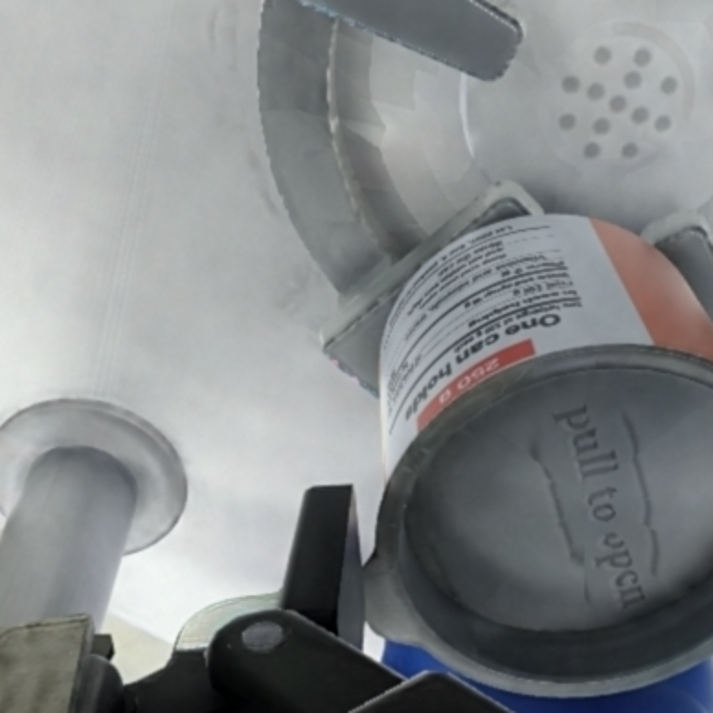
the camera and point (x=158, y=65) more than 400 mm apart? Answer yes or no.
no

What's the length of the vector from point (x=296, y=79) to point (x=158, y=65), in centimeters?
around 2.8 cm

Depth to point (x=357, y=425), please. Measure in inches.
around 9.8 in

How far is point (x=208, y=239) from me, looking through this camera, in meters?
around 0.227 m

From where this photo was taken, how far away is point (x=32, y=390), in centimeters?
around 24.6 cm

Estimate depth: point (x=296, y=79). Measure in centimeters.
around 19.9 cm

